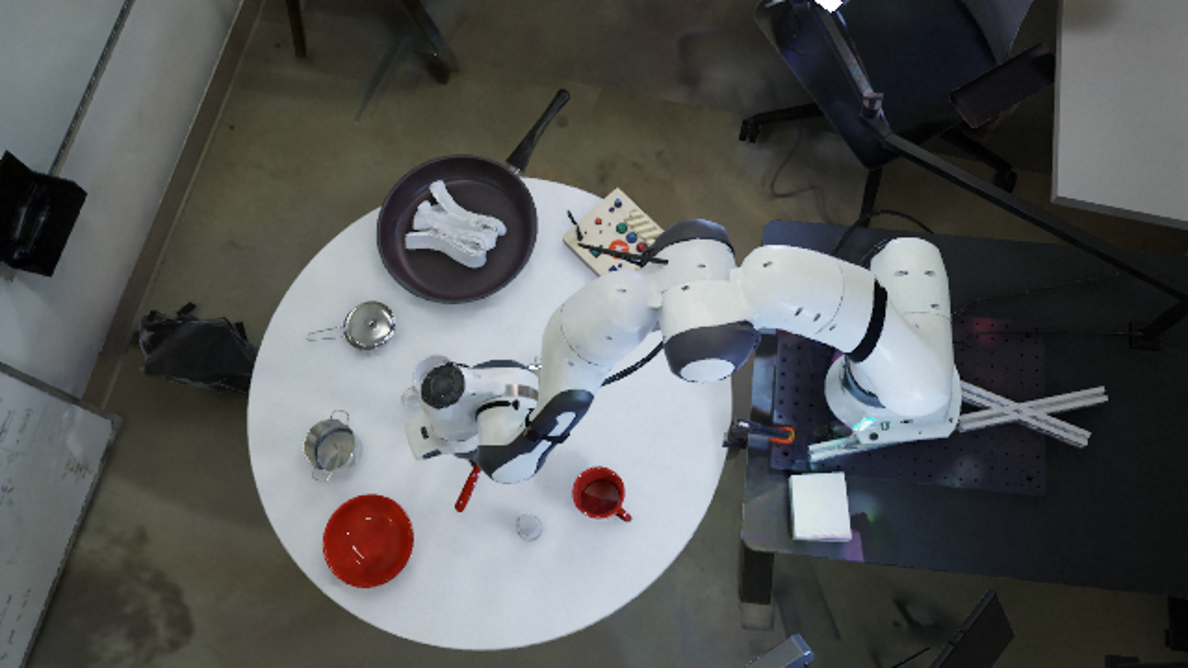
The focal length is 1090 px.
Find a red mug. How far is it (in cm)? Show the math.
Position in the image: (604, 496)
Opposite edges: (592, 467), (605, 521)
Size in the image = sqrt((605 - 592)^2 + (521 - 467)^2) = 56 px
Physical size: about 10.1 cm
Distance from the camera = focal length * physical size / size in the image = 1090 * 10.1 / 56 = 196.6 cm
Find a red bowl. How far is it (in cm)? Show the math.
Position in the image: (364, 529)
Opposite edges: (368, 493), (368, 588)
Size in the image = 588 - 493 = 95 px
Physical size: about 16.5 cm
Distance from the camera = focal length * physical size / size in the image = 1090 * 16.5 / 95 = 189.3 cm
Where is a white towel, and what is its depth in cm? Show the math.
Position in the image: (439, 229)
Opposite edges: (417, 210), (485, 254)
Size in the image = sqrt((485 - 417)^2 + (254 - 210)^2) = 81 px
Physical size: about 15.7 cm
Distance from the camera = focal length * physical size / size in the image = 1090 * 15.7 / 81 = 211.3 cm
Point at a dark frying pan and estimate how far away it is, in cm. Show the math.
Position in the image: (466, 175)
Opposite edges: (463, 154), (523, 266)
Size in the image = sqrt((523 - 463)^2 + (266 - 154)^2) = 127 px
Physical size: about 25.6 cm
Distance from the camera = focal length * physical size / size in the image = 1090 * 25.6 / 127 = 219.7 cm
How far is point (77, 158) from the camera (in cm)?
253.7
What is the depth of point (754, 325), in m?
1.379
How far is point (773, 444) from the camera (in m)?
1.868
